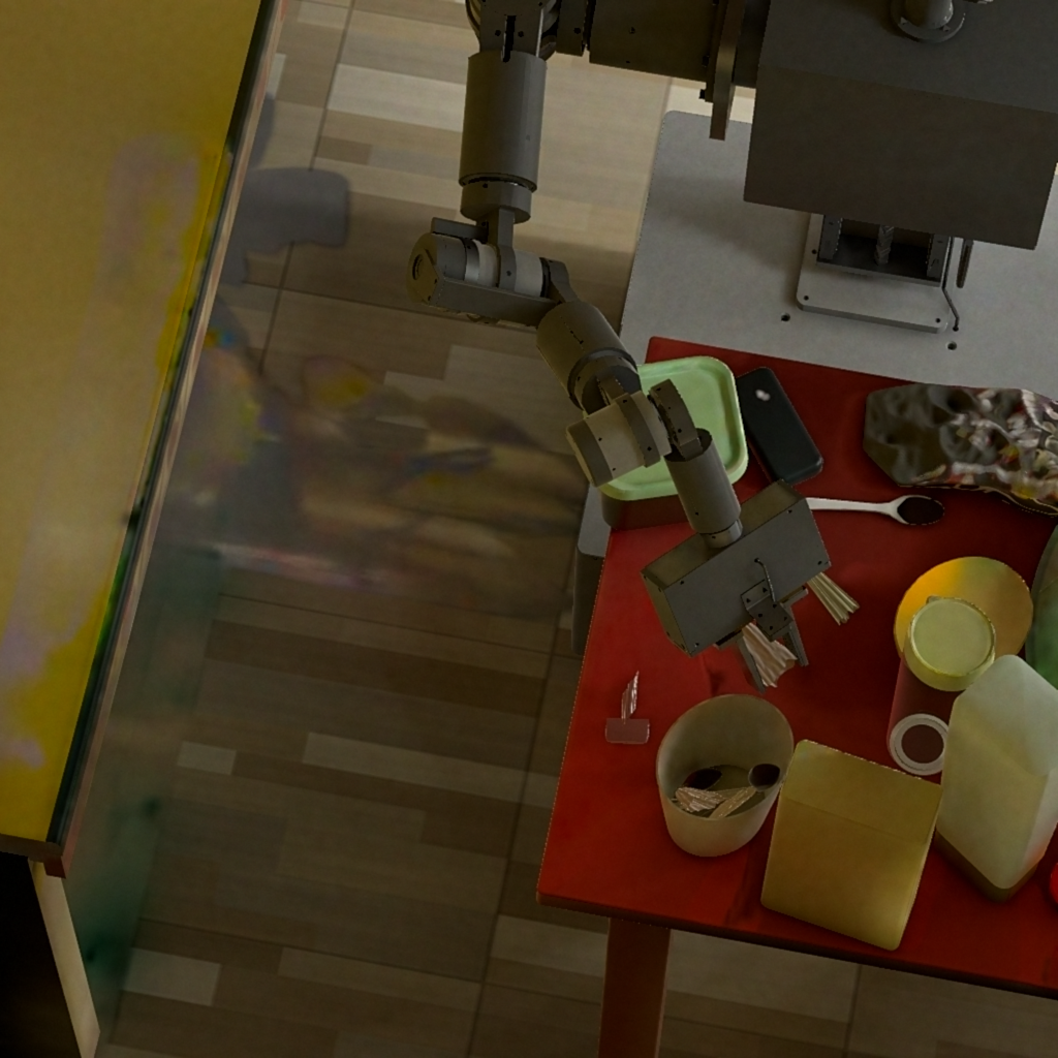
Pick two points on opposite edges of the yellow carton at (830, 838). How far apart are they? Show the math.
Physical size ≈ 13.4 cm
Endpoints: (775, 820), (922, 869)
Size in pixels = √((922 − 775)² + (869 − 820)²) = 155 px
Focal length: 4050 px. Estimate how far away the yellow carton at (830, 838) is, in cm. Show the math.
Distance = focal length × physical size ÷ size in pixels = 4050 × 13.4 ÷ 155 = 350.1 cm
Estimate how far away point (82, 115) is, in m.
4.159
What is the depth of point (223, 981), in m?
4.511
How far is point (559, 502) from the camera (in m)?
4.775
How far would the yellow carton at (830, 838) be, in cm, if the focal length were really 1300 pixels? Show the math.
Distance = focal length × physical size ÷ size in pixels = 1300 × 13.4 ÷ 155 = 112.4 cm
